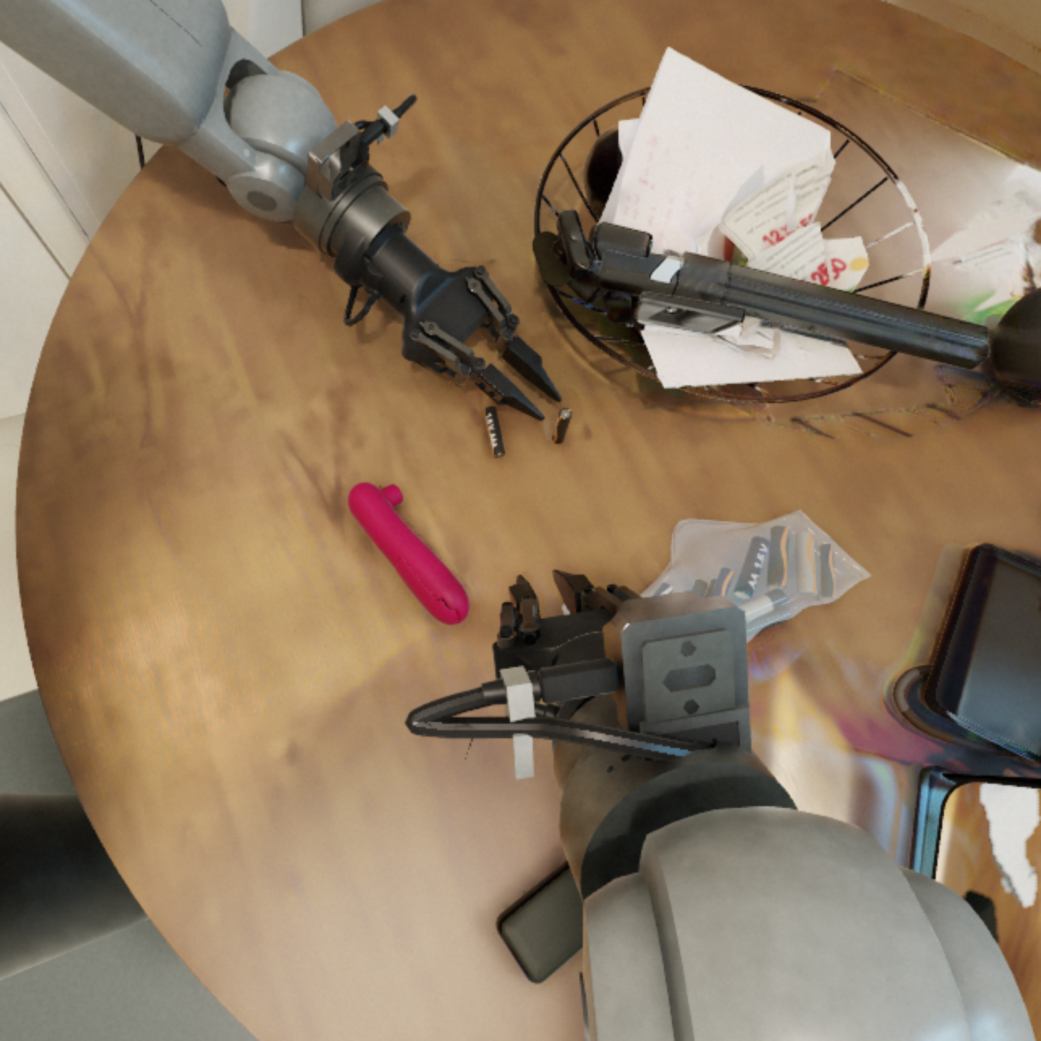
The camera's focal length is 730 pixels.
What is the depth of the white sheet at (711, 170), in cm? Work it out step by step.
Physical span ≈ 14.7 cm
Endpoints: (631, 138), (817, 212)
Apparent span = √((817 - 631)² + (212 - 138)²) = 200 px
Distance = focal length · physical span / apparent span = 730 · 14.7 / 200 = 53.7 cm
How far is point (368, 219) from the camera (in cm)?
53.8
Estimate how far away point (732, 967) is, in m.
0.153
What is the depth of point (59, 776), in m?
0.998
